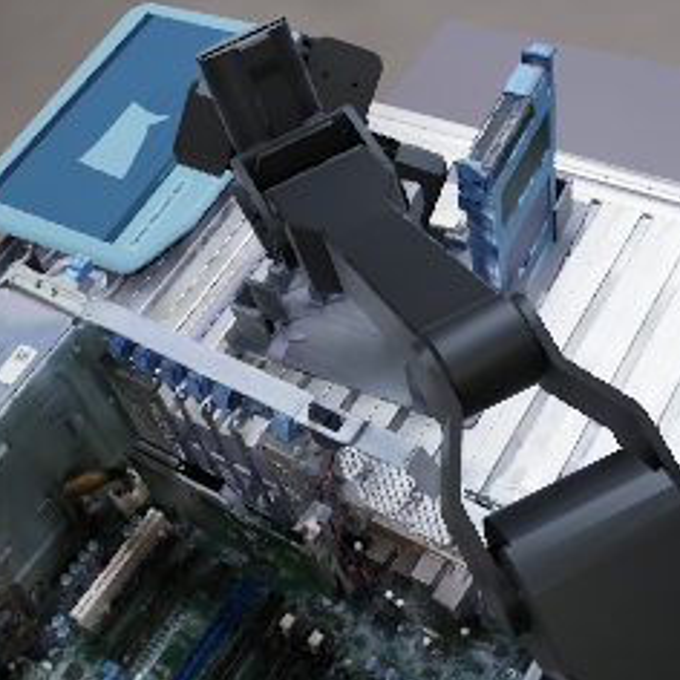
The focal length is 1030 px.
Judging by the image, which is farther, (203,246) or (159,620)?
(203,246)

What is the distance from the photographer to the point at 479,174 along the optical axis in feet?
2.08

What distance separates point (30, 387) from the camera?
596 millimetres

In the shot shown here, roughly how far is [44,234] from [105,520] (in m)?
0.29

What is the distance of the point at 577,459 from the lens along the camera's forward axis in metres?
0.70

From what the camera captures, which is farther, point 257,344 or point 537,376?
point 257,344

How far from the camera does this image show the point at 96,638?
2.080 feet

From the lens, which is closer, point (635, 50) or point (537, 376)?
point (537, 376)

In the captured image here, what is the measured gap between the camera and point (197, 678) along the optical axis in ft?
2.03

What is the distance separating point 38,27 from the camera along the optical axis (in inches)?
89.81

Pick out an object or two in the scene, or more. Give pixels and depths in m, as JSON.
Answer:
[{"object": "hard drive", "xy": [494, 206], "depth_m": 0.654}]

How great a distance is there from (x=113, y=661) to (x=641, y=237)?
49.0 cm

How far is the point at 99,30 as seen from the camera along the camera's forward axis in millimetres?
2231

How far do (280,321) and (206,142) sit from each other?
6.15 inches

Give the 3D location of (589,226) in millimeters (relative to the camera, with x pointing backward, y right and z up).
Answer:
(-806, 190, 87)

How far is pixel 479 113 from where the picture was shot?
1.34 metres

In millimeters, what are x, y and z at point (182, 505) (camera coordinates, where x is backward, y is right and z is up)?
(-659, -102, -107)

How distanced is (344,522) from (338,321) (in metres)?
0.18
